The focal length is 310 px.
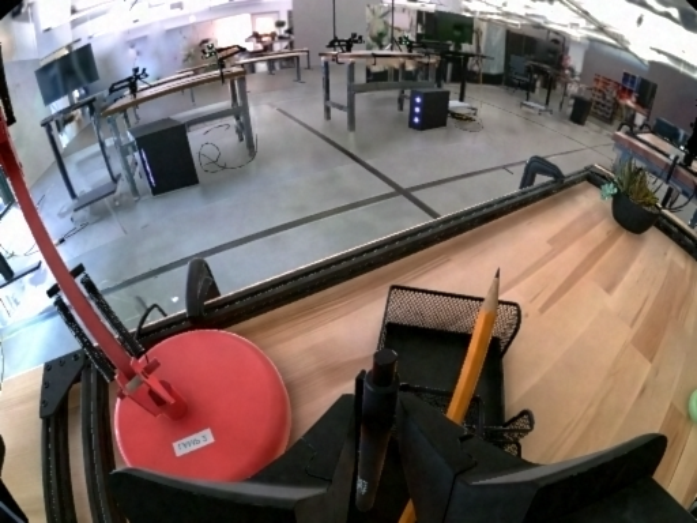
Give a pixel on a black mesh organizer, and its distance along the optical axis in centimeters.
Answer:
(434, 353), 23.7 centimeters

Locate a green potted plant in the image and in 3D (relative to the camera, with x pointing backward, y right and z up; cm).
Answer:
[635, 210], at (-34.1, 46.1, 8.2)

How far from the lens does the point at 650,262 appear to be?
31.7cm

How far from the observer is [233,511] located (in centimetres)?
2.6

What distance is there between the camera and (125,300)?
4.447 ft

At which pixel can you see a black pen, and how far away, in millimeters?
(372, 406), 78 millimeters

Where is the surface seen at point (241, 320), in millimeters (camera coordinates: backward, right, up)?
(-264, -96, -53)

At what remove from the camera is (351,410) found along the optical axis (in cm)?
8.1

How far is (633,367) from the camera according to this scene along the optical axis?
0.664 ft

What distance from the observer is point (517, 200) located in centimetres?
39.2

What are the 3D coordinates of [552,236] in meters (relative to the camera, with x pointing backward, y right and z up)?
(-0.362, 0.280, 0.035)

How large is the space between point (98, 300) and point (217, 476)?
0.12 m

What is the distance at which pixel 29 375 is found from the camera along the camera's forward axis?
0.631 ft

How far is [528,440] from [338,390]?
152mm

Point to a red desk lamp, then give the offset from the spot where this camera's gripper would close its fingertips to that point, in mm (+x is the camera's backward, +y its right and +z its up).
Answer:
(206, 401), offset (-83, -104, -47)

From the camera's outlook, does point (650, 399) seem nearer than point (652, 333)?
Yes

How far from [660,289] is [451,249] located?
333mm

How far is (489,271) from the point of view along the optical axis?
31.2 cm

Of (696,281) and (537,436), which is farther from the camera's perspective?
(696,281)

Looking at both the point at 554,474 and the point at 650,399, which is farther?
the point at 650,399

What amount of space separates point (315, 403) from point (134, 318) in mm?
1499

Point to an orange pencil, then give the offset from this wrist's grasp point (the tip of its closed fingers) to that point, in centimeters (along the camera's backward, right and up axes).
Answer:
(462,386), offset (-1.1, 3.6, 0.0)
